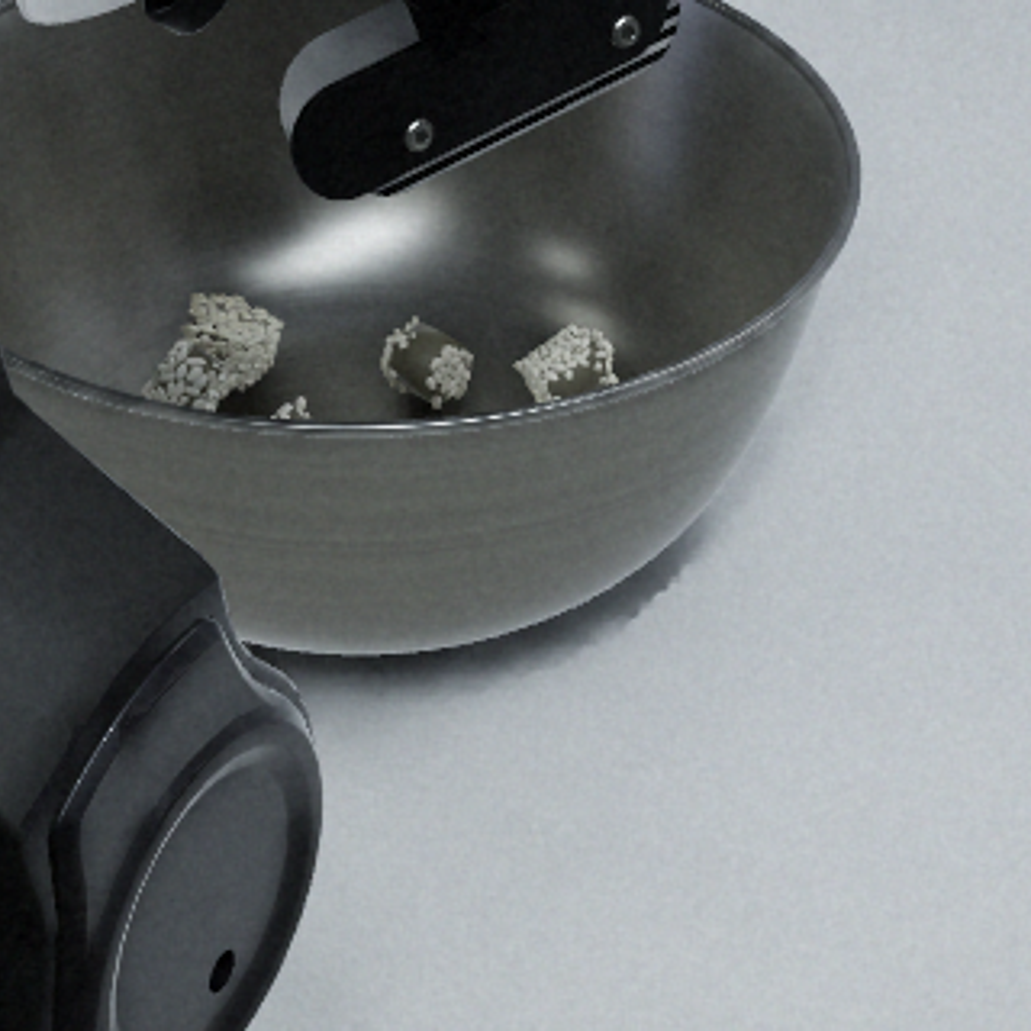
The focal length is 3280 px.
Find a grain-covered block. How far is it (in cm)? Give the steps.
Pixel: (220, 314)
Edge pixels: (195, 293), (268, 366)
Apparent size = √((268 - 195)² + (366 - 293)²) = 103 px
Real size ≈ 2.5 cm
Depth = focal length · real size / apparent size = 3280 · 2.5 / 103 = 79.6 cm
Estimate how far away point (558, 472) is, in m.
0.645
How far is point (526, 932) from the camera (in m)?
0.650
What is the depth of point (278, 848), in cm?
41.6
